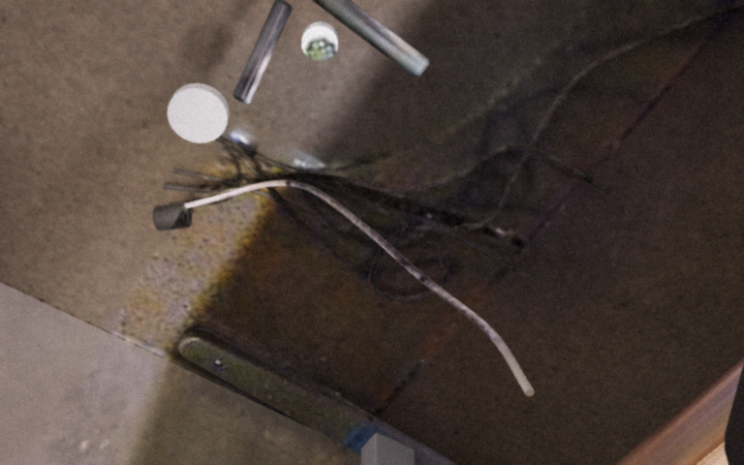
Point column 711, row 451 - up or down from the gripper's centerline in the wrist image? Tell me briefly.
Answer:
Direction: down.
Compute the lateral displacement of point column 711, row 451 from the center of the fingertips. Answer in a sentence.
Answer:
It comes to 0.110 m right.
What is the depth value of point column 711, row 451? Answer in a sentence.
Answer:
That's 0.269 m.
